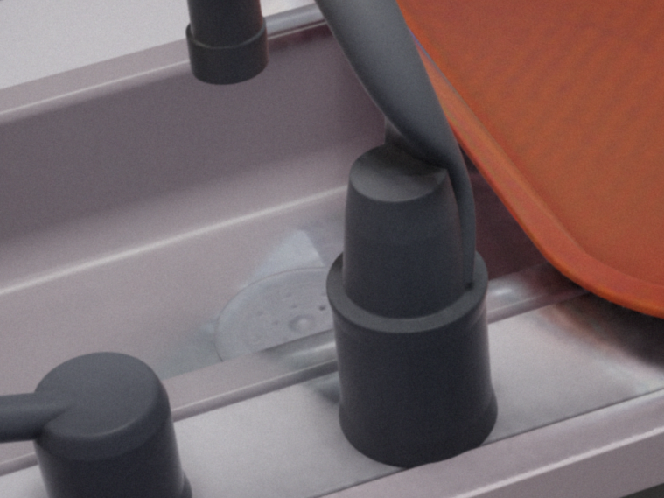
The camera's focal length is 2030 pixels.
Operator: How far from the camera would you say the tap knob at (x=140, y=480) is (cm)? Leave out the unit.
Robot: 50.8
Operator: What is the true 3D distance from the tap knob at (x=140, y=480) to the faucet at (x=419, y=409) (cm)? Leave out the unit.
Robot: 7.5
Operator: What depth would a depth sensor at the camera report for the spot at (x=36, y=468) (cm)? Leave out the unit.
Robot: 55.1
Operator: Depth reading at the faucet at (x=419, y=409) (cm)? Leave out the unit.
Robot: 52.6
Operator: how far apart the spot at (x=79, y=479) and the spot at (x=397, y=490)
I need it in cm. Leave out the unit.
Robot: 8.4
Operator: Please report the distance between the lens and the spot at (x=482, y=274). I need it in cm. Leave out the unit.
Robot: 52.3
